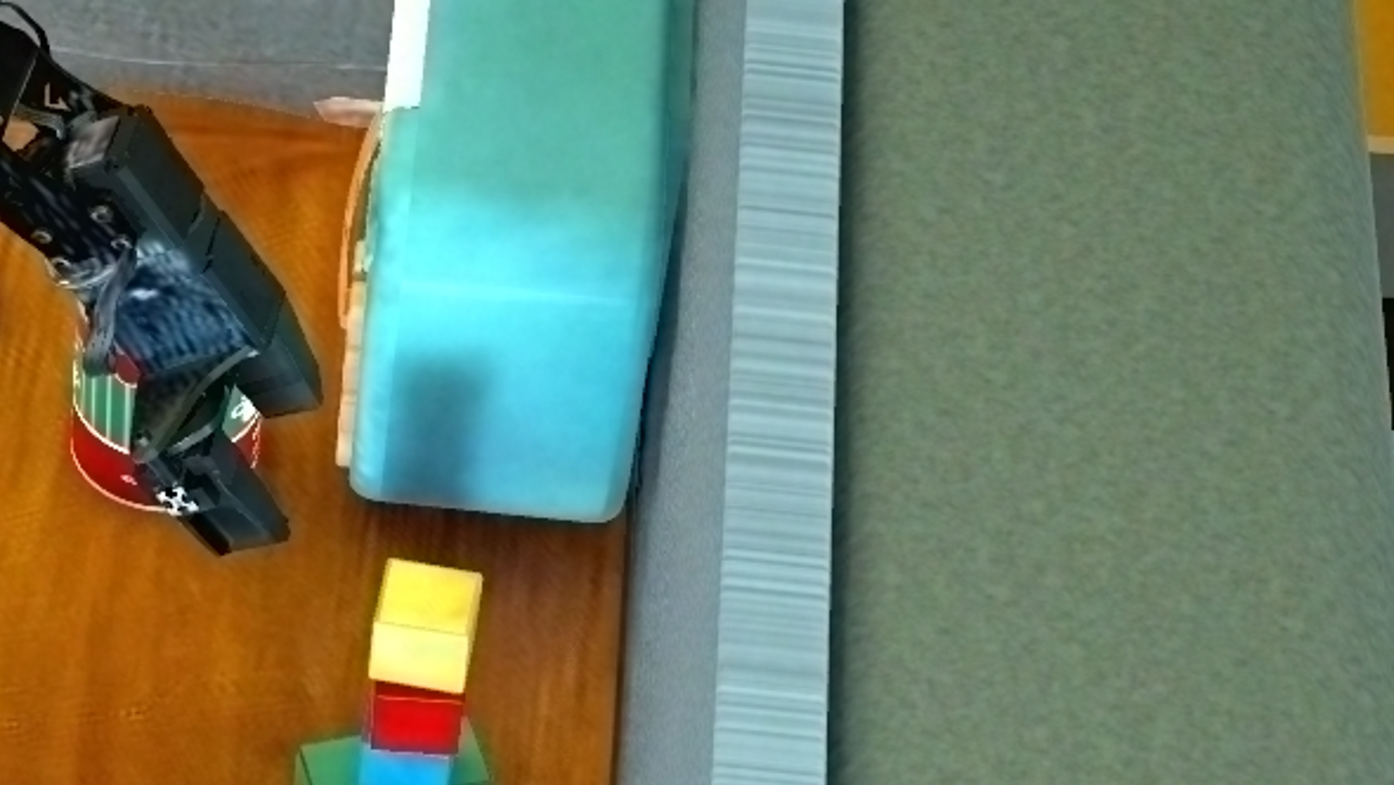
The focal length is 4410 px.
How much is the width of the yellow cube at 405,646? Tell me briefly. Probably around 0.03 m.
